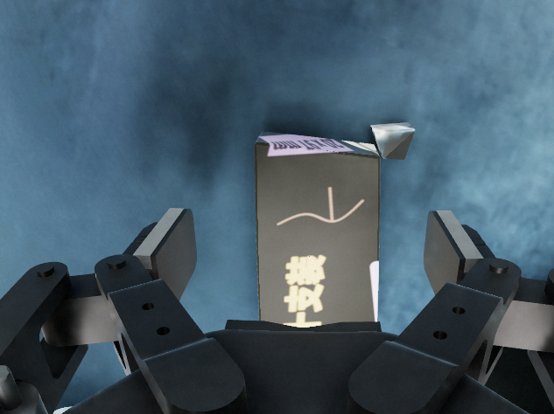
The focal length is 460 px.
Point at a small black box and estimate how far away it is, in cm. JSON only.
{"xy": [324, 262], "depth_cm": 16.8}
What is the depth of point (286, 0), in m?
0.157
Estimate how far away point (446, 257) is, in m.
0.126
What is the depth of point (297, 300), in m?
0.173
